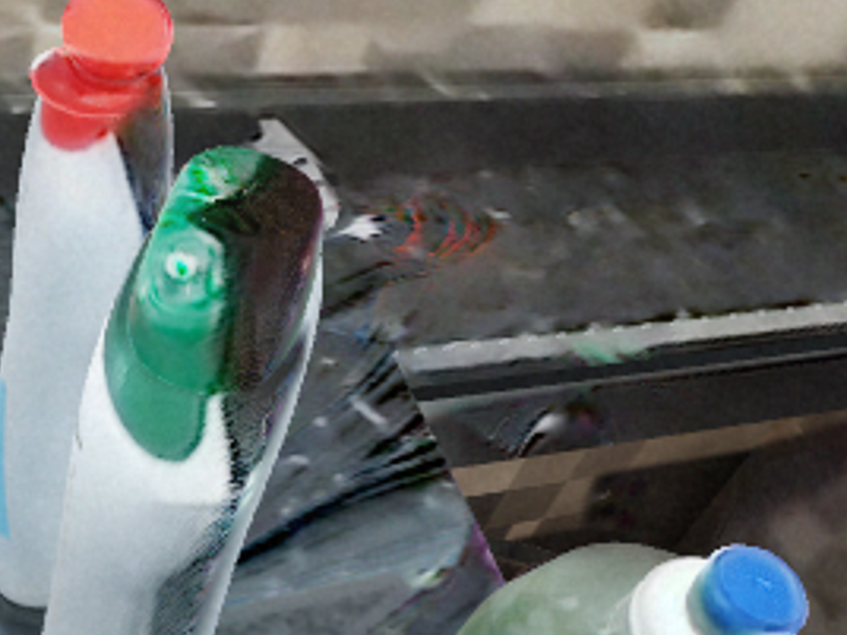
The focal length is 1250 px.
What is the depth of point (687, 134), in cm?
80.0
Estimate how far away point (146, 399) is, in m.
0.261
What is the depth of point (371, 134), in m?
0.710
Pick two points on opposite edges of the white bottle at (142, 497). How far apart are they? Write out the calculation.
True span ≈ 4.4 cm
Endpoints: (69, 473), (245, 532)
Span in pixels = √((245 − 69)² + (532 − 473)²) = 186 px
